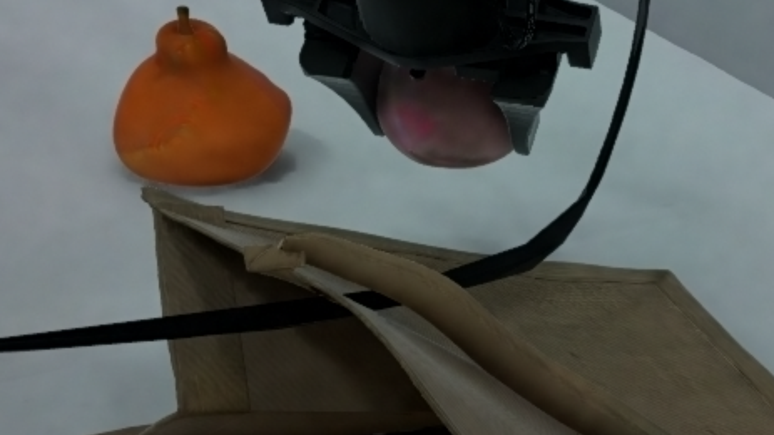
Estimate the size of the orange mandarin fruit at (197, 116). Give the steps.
Real span ~ 8.5 cm
Endpoints: (133, 70), (267, 168)
Span in pixels = sqrt((267 - 133)**2 + (168 - 70)**2) = 166 px
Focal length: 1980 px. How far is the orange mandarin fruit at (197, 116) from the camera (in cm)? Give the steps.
Distance from the camera = focal length * real span / span in pixels = 1980 * 8.5 / 166 = 101.4 cm
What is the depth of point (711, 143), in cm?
108.5
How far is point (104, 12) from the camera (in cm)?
125.2
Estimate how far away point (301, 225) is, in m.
0.777
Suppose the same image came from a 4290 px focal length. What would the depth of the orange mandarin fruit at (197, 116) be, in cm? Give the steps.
Distance from the camera = focal length * real span / span in pixels = 4290 * 8.5 / 166 = 219.7 cm
